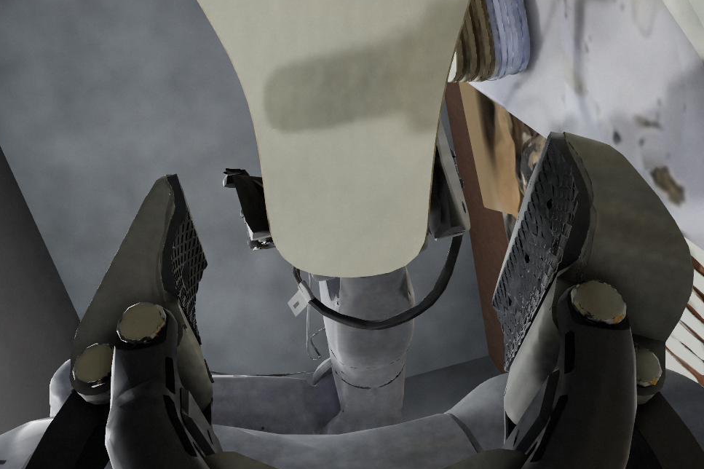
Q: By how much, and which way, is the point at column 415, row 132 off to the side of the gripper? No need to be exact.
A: right by 2 cm
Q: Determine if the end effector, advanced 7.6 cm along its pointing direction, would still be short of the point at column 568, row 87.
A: yes
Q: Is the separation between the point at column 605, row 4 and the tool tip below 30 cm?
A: yes
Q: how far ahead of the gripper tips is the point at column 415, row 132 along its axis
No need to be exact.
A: 2 cm
